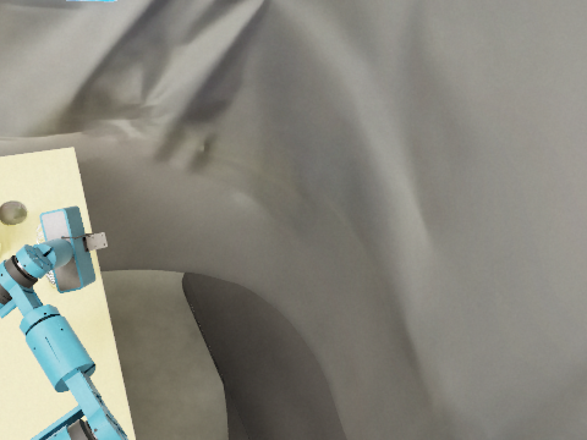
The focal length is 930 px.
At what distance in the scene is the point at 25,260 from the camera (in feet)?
4.69

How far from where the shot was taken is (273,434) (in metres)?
2.54

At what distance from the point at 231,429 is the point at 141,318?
41.8cm

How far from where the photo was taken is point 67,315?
1.84m

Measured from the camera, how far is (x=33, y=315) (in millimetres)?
1401

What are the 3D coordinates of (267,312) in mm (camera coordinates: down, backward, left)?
(272, -2738, 77)

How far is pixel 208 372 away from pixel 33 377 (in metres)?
0.90

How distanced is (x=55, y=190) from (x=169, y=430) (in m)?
0.84

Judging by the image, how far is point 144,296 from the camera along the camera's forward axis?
271.2 cm

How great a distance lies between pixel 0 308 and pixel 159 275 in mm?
1306

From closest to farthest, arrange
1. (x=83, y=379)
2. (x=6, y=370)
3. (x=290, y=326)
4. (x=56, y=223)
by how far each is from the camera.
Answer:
1. (x=83, y=379)
2. (x=56, y=223)
3. (x=6, y=370)
4. (x=290, y=326)

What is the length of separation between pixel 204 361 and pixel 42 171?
2.799ft

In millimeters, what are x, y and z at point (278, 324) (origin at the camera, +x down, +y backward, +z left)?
(306, -2719, 45)

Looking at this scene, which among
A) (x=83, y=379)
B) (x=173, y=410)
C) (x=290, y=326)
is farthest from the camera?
(x=290, y=326)

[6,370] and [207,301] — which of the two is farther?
[207,301]

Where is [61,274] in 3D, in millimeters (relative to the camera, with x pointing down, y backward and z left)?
(93, -1603, 396)

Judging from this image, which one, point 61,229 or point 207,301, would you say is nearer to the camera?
point 61,229

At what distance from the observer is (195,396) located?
2575 mm

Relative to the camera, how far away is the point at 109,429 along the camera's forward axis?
131.5 cm

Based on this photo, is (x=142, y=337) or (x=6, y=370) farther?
(x=142, y=337)

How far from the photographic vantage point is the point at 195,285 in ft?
9.01

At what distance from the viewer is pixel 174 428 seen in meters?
2.52

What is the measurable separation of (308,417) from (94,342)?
3.024ft
